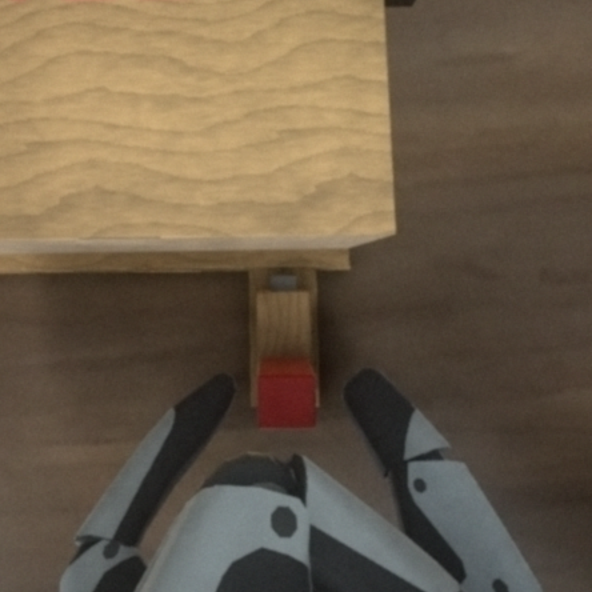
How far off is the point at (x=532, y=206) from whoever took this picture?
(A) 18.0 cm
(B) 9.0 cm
(A)
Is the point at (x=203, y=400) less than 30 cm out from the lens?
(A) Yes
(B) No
(A)
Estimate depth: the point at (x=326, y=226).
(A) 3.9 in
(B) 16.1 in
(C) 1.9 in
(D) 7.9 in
(A)
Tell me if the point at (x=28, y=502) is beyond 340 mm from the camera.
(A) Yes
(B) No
(B)
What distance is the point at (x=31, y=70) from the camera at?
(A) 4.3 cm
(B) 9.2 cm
(B)
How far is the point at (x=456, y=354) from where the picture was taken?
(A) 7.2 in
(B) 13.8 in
(A)
